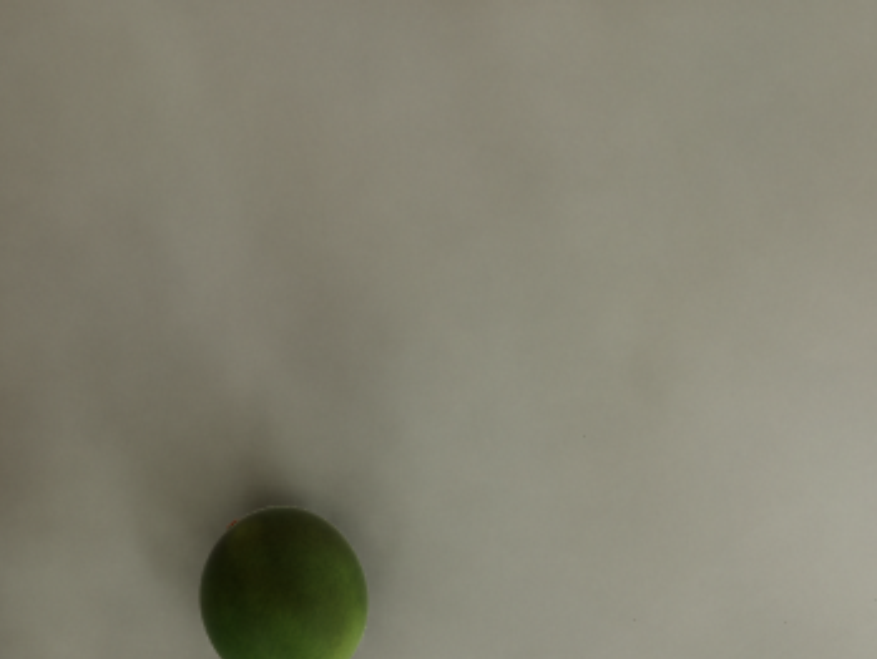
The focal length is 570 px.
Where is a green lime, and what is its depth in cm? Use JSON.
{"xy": [305, 625], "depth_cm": 17.6}
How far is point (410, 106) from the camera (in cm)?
22.9
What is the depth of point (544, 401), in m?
0.23
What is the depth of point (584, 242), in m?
0.23
